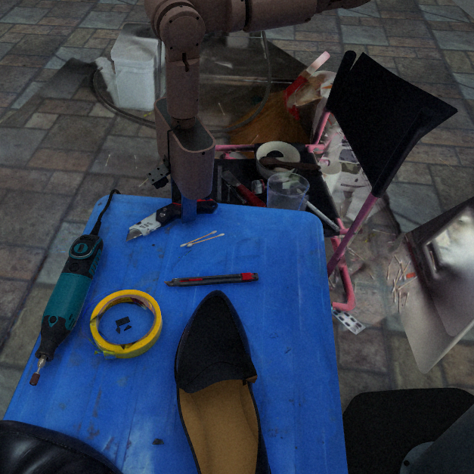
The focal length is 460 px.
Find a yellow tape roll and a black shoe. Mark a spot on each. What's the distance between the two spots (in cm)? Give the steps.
Yellow tape roll: pixel (128, 352), depth ≈ 61.2 cm
Black shoe: pixel (224, 431), depth ≈ 52.5 cm
Gap across the image ≈ 13.4 cm
Depth gap = 61.2 − 52.5 = 8.7 cm
Straight-line distance = √(gap across the image² + depth gap²) = √(13.4² + 8.7²) = 16.0 cm
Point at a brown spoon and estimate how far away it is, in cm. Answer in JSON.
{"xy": [299, 165], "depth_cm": 114.7}
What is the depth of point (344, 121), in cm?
109.4
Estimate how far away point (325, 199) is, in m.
1.123
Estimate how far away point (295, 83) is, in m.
1.874
